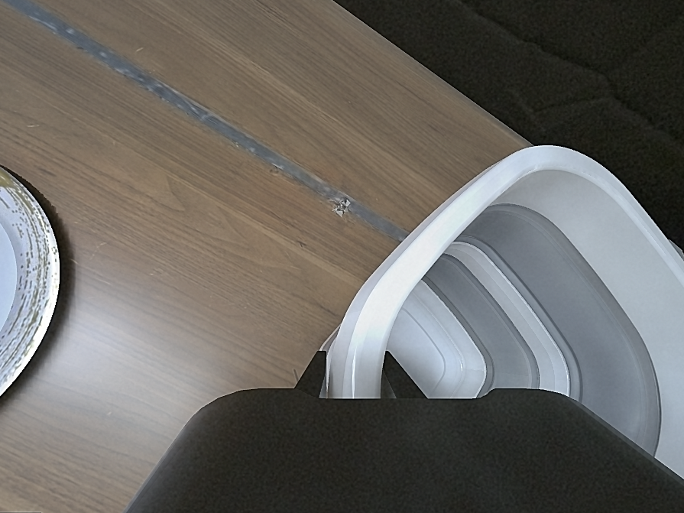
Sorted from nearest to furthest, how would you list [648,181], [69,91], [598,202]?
[598,202] → [69,91] → [648,181]

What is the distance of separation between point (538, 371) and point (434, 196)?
227 millimetres

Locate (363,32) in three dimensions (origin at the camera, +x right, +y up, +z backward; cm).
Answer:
(2.9, 31.3, -46.5)

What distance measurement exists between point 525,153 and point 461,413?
18.8 cm

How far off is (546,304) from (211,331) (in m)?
0.29

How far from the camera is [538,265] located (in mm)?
259

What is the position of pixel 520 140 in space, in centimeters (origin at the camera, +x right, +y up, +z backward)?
(26.8, 17.5, -50.8)

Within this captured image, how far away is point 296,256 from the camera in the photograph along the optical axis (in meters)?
0.35

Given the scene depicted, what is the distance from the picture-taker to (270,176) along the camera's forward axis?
362mm

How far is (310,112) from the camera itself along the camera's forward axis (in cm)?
40.1

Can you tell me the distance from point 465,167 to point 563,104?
6.69 inches

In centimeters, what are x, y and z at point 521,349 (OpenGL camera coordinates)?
(16.8, -8.8, -31.3)

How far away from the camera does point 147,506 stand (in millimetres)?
21

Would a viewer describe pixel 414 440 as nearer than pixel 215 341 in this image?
Yes

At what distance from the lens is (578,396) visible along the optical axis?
0.27 m

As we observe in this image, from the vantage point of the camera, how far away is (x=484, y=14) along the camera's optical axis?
1.366 ft

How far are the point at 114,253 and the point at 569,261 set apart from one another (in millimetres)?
375

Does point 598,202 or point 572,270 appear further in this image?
point 572,270

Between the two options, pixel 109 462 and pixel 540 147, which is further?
pixel 109 462

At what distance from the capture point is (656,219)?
57.0 centimetres

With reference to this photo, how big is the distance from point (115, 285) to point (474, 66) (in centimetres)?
51.9

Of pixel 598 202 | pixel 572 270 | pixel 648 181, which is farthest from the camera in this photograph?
pixel 648 181

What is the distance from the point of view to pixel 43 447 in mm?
242
